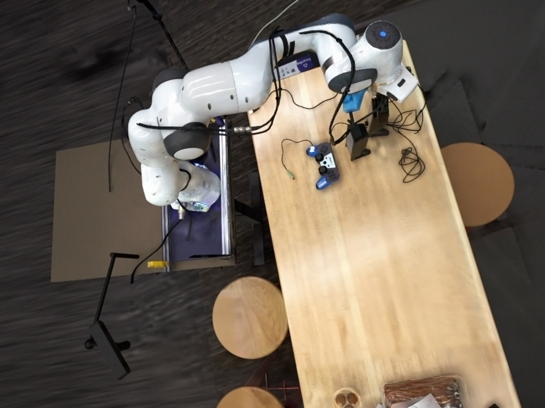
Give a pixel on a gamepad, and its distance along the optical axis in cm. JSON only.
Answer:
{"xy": [325, 156], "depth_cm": 124.8}

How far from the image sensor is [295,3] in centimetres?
254.1

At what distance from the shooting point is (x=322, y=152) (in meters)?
1.254

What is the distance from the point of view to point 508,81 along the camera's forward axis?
2105 mm

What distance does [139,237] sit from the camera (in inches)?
61.67

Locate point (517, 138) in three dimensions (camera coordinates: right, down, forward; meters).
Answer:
(1.323, -0.352, 2.040)

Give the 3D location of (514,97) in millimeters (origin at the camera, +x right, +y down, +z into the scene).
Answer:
(1332, -588, 2081)

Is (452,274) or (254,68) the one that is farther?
(452,274)

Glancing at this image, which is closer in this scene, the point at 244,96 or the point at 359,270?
the point at 244,96

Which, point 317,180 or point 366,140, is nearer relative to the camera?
point 366,140

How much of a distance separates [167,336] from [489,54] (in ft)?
8.309

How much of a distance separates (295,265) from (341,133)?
0.474 m

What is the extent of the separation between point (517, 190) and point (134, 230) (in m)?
1.923

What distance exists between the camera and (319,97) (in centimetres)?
133.7

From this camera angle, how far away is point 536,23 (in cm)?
212.1

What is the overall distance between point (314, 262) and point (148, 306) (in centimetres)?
157.8

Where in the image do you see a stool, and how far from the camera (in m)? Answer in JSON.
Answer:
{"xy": [259, 322], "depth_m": 1.559}

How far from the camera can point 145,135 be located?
0.886m

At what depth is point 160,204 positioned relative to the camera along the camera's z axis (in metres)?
1.132
